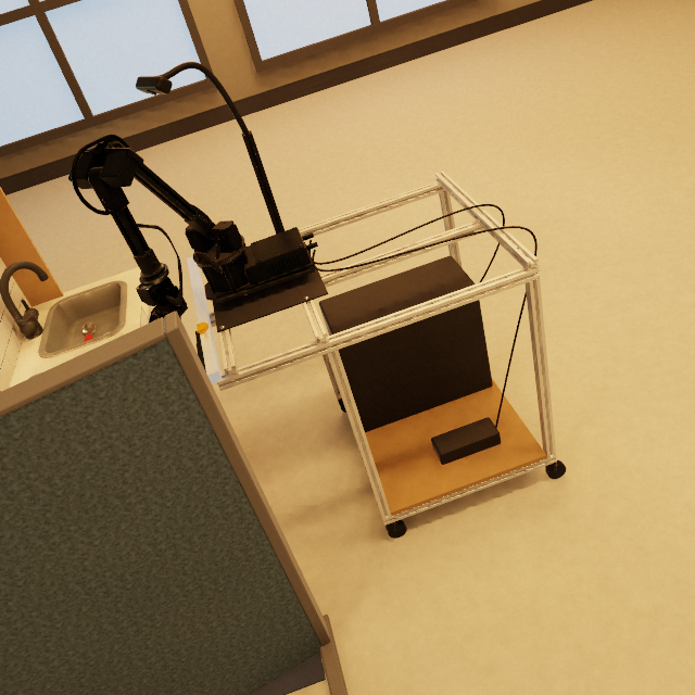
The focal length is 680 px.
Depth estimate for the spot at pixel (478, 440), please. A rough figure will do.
Roughly 1.5 m from the viewpoint.
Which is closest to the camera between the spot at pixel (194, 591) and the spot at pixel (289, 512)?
The spot at pixel (194, 591) is in front.
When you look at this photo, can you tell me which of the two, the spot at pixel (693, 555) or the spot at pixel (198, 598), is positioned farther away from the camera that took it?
My answer is the spot at pixel (693, 555).
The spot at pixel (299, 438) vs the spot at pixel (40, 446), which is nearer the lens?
The spot at pixel (40, 446) is closer to the camera.
